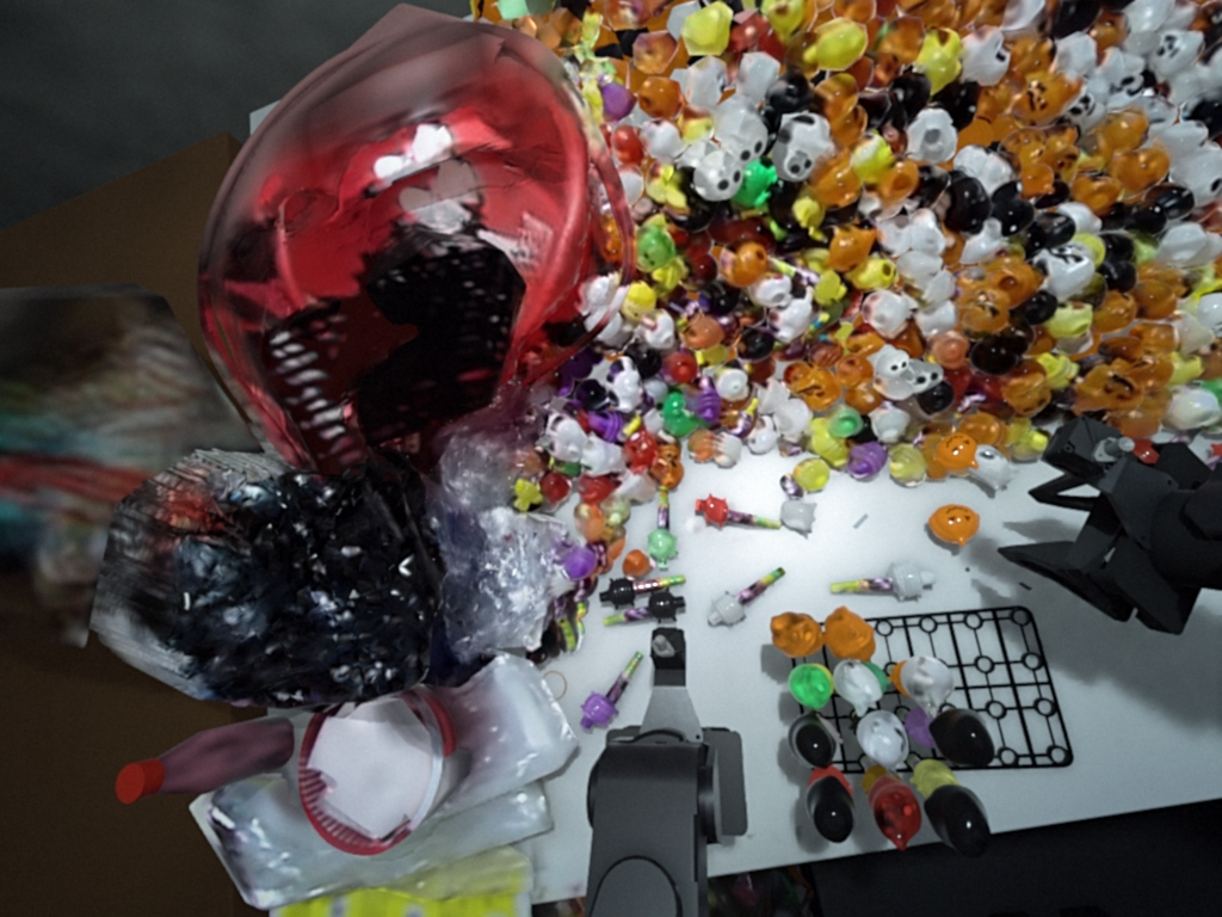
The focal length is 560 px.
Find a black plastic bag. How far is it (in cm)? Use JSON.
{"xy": [235, 605], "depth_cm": 44.8}
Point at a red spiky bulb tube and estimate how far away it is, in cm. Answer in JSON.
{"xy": [713, 509], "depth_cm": 54.0}
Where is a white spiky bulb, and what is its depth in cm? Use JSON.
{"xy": [909, 579], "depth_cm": 48.5}
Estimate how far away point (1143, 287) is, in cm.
47.8
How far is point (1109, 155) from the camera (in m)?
0.514
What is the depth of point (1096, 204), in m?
0.501
